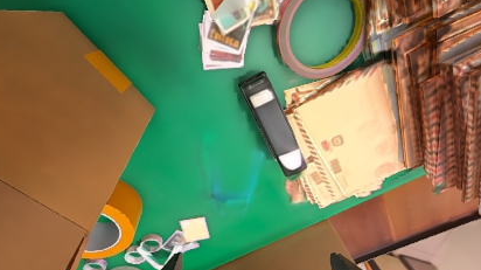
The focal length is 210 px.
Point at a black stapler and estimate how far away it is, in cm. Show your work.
Location: (286, 145)
Edge pixels: (250, 77), (300, 177)
Apparent size = √((300 − 250)² + (177 − 77)²) = 112 px
Physical size ≈ 12.9 cm
Depth = focal length × physical size ÷ apparent size = 210 × 12.9 ÷ 112 = 24.2 cm
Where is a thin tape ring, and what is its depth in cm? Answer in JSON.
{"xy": [362, 0], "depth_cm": 19.7}
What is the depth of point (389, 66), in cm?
21.8
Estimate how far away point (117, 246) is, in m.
0.275
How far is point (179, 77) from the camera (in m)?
0.227
